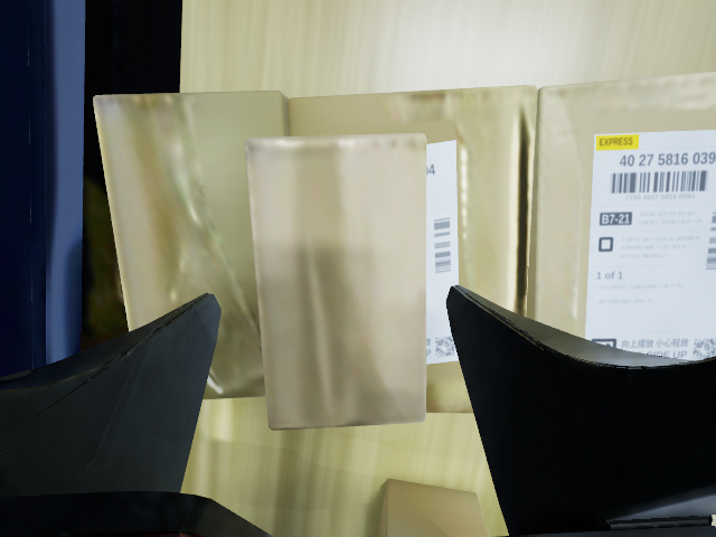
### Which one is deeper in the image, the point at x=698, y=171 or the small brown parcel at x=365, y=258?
point at x=698, y=171

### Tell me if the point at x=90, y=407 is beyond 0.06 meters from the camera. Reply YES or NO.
YES

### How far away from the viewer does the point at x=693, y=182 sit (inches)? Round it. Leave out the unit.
8

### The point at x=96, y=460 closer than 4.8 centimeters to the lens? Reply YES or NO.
NO

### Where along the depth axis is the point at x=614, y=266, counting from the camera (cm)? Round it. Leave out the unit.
23

